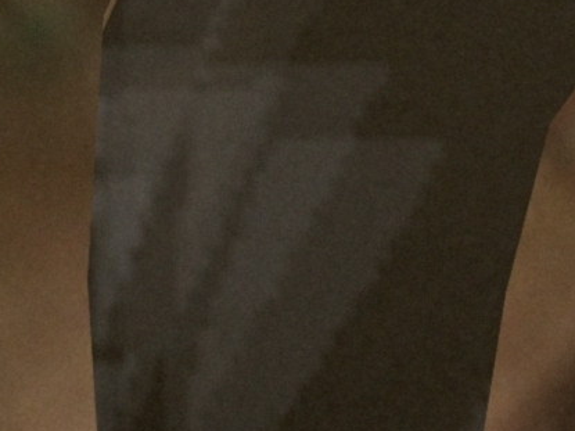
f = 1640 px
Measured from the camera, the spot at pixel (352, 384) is 87 millimeters away.
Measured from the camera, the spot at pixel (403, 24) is 72 millimeters away.
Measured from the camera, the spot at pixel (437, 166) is 77 millimeters away.
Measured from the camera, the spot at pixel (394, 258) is 81 millimeters away.
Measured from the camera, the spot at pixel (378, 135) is 76 millimeters away.
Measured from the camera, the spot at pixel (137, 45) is 72 millimeters away.
